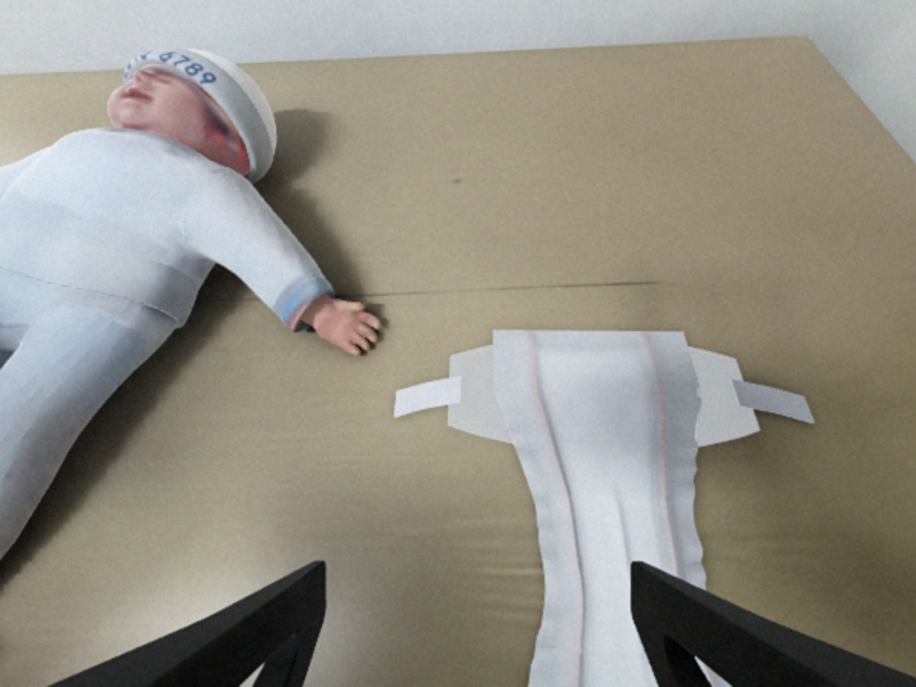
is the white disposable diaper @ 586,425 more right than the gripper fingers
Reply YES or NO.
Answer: YES.
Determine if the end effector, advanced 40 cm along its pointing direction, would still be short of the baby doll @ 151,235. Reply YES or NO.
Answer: NO.
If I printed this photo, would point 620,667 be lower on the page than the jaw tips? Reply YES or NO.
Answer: YES.
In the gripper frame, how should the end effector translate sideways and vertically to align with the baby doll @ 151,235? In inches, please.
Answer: 9.5 left, 5.1 up
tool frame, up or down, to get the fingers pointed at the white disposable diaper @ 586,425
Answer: down
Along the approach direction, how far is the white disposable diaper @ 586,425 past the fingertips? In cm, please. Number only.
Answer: 17.9
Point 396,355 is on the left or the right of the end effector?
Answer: left
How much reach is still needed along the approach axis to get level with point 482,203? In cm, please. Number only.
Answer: 29.0
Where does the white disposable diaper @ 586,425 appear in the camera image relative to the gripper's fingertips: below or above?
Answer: Above.
